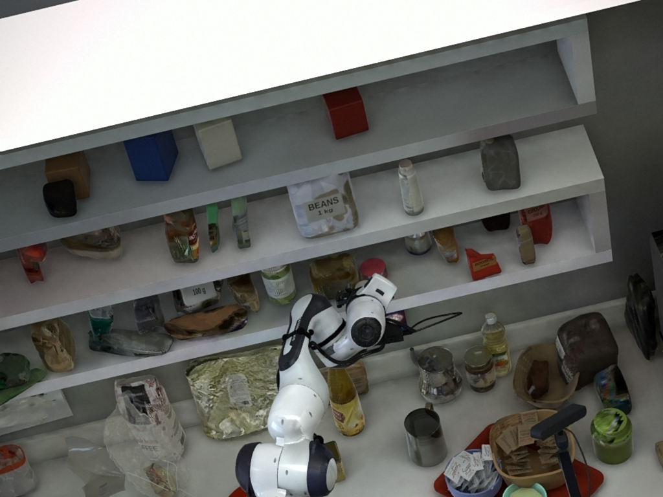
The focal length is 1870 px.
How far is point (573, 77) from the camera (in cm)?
419.8
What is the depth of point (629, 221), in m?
4.772
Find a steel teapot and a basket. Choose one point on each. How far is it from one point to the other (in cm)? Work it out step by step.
Steel teapot: pixel (436, 368), depth ≈ 486.1 cm
Basket: pixel (547, 387), depth ≈ 485.7 cm
Offset across the image ≈ 29.4 cm
Depth offset = 486.1 − 485.7 = 0.4 cm
Total distance = √(offset across the image² + depth offset²) = √(29.4² + 0.4²) = 29.4 cm
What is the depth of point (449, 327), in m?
4.940
